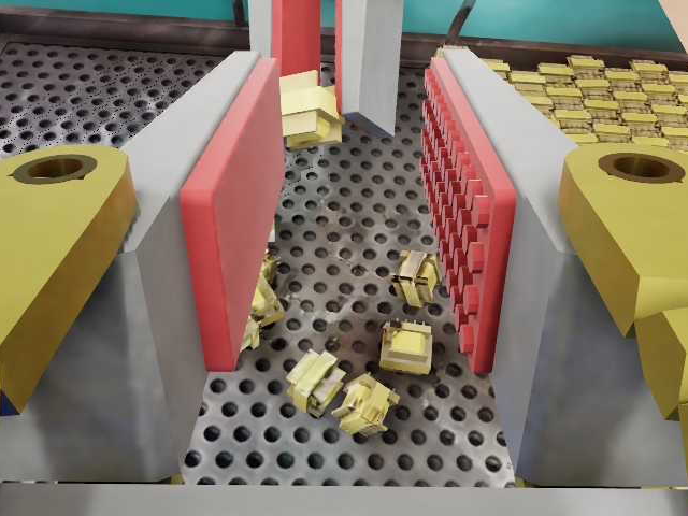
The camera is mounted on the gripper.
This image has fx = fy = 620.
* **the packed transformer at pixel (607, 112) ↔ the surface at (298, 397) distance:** 211 mm
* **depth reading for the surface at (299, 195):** 275 mm
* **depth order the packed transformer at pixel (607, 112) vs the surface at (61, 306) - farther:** The packed transformer at pixel (607, 112)
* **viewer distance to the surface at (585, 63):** 326 mm
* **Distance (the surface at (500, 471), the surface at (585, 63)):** 222 mm
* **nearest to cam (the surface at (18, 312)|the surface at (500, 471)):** The surface at (18, 312)
